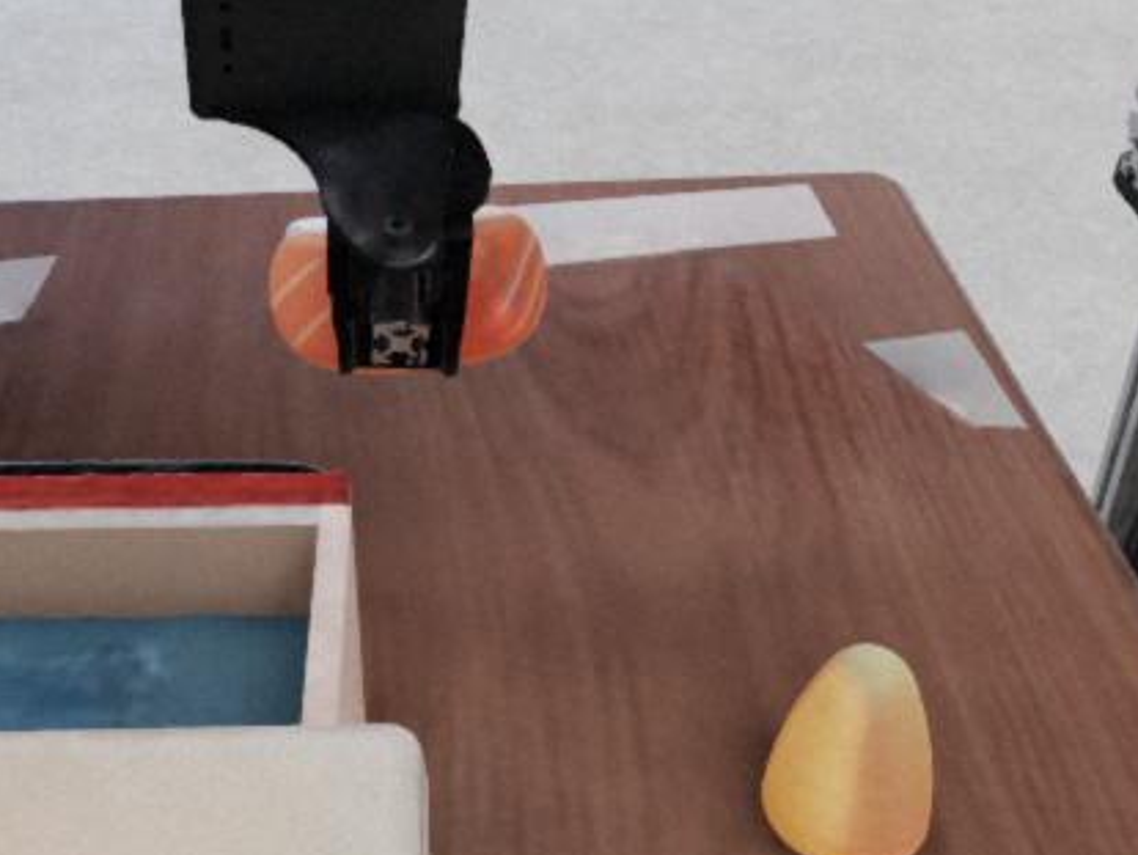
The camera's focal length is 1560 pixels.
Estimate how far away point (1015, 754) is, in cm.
34.2
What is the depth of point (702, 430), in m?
0.437
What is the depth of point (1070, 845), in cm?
32.3
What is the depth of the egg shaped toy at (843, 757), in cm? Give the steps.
Actual size ≈ 3.3 cm
Endpoints: (769, 757), (931, 757)
Size in pixels = 931 − 769 = 162 px
Distance = focal length × actual size / size in pixels = 1560 × 3.3 / 162 = 31.8 cm
